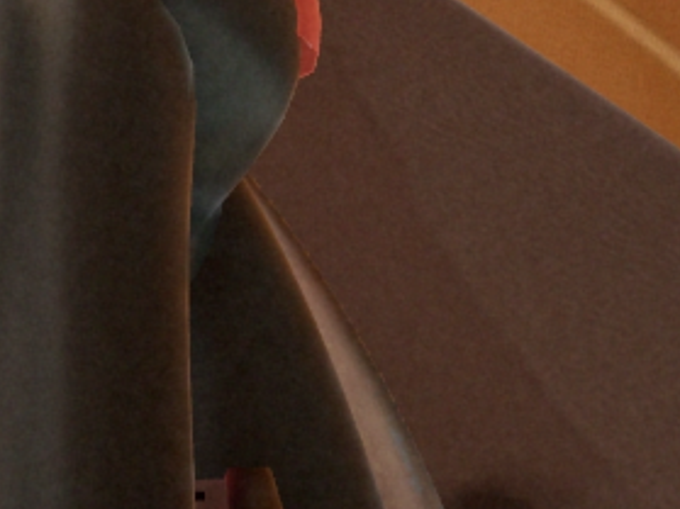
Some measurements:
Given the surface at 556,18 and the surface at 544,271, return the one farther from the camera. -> The surface at 556,18
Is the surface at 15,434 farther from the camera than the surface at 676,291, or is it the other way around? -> The surface at 676,291
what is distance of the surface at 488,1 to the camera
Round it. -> 137 cm
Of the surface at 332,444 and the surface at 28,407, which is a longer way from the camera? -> The surface at 332,444
